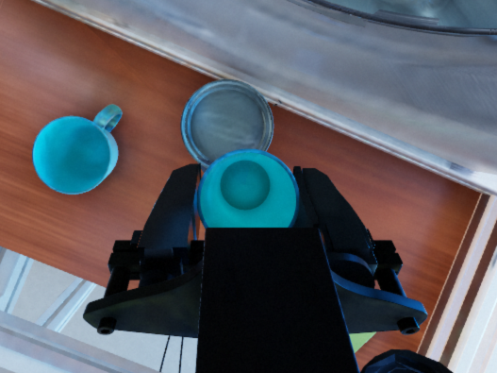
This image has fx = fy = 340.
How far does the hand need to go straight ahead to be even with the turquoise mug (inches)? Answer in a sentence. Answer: In the gripper's forward direction, the gap from the tips to the turquoise mug measures 4.6 in.
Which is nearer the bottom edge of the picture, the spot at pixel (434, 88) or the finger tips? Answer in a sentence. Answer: The finger tips are closer to the bottom edge than the spot at pixel (434, 88).
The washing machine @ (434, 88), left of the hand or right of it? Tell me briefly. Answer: Measured against the claw, the washing machine @ (434, 88) lies right.
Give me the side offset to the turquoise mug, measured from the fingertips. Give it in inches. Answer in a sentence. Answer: To line the gripper up with the turquoise mug, it needs to move 5.2 in to the left.
